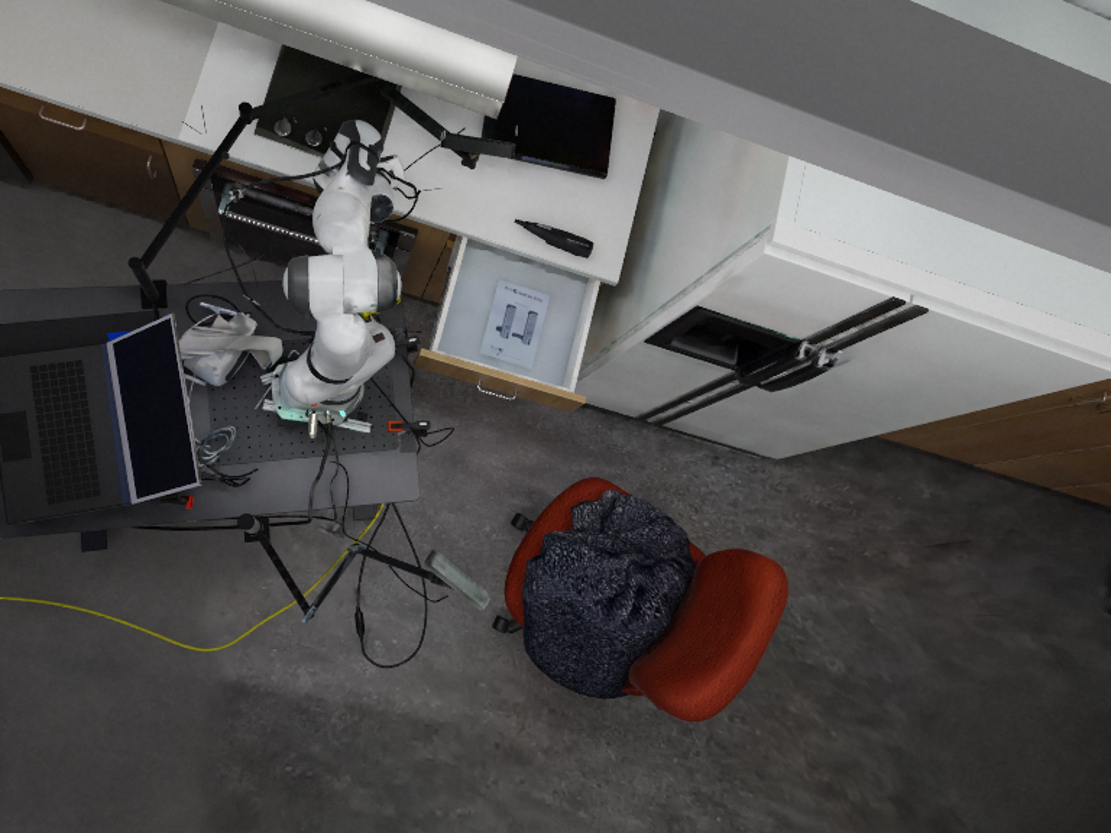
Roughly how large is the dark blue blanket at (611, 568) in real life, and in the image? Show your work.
Real span ≈ 58.3 cm
Endpoints: (549, 677), (650, 503)
Span in pixels = √((650 − 549)² + (677 − 503)²) = 201 px
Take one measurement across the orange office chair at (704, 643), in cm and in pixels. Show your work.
Real span ≈ 48.9 cm
Endpoints: (670, 715), (750, 551)
Span in pixels = √((750 − 670)² + (715 − 551)²) = 182 px
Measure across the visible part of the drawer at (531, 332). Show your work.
Real span ≈ 40.4 cm
Endpoints: (439, 303), (584, 350)
Span in pixels = √((584 − 439)² + (350 − 303)²) = 152 px
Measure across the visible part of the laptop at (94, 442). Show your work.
Real span ≈ 38.5 cm
Endpoints: (78, 345), (105, 508)
Span in pixels = √((105 − 78)² + (508 − 345)²) = 165 px
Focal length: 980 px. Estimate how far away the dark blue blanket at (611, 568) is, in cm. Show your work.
Distance = focal length × real span / span in pixels = 980 × 58.3 / 201 = 284.2 cm
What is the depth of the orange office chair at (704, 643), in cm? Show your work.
Distance = focal length × real span / span in pixels = 980 × 48.9 / 182 = 263.3 cm
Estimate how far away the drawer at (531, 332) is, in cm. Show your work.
Distance = focal length × real span / span in pixels = 980 × 40.4 / 152 = 260.5 cm
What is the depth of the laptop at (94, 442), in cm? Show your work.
Distance = focal length × real span / span in pixels = 980 × 38.5 / 165 = 228.7 cm
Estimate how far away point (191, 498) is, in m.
2.387
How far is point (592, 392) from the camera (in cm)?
318.5
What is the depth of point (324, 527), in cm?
319.7
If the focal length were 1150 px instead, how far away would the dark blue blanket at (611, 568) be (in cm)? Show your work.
Distance = focal length × real span / span in pixels = 1150 × 58.3 / 201 = 333.6 cm
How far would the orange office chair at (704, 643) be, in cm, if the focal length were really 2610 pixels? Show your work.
Distance = focal length × real span / span in pixels = 2610 × 48.9 / 182 = 701.3 cm
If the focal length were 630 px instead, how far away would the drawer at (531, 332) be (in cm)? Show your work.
Distance = focal length × real span / span in pixels = 630 × 40.4 / 152 = 167.4 cm
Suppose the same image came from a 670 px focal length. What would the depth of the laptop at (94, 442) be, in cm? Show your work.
Distance = focal length × real span / span in pixels = 670 × 38.5 / 165 = 156.3 cm
